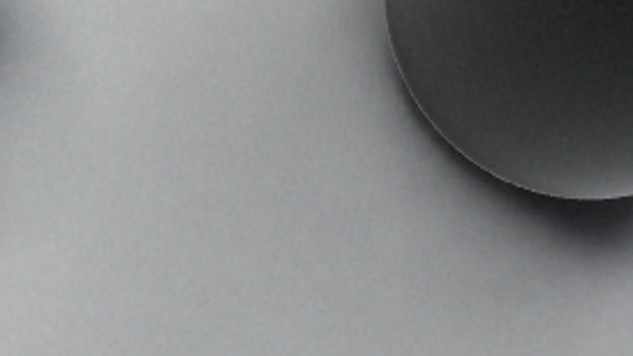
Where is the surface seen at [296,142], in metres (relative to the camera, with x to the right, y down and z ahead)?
(-0.003, -0.005, 0.236)

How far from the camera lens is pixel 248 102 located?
0.235 meters

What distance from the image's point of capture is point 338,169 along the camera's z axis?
0.237 metres

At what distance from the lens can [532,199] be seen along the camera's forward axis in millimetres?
243

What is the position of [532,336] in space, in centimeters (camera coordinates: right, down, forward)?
(3.2, 2.4, 24.0)

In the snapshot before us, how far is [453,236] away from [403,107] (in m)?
0.021

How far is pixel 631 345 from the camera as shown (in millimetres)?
244

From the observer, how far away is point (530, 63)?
189mm

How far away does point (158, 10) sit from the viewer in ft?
0.766

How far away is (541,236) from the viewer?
0.243m

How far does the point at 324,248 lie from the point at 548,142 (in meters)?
0.043

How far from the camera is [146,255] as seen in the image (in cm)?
22.8

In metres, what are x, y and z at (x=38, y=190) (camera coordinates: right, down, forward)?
(-0.040, 0.002, 0.226)

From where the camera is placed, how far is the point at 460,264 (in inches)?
9.42
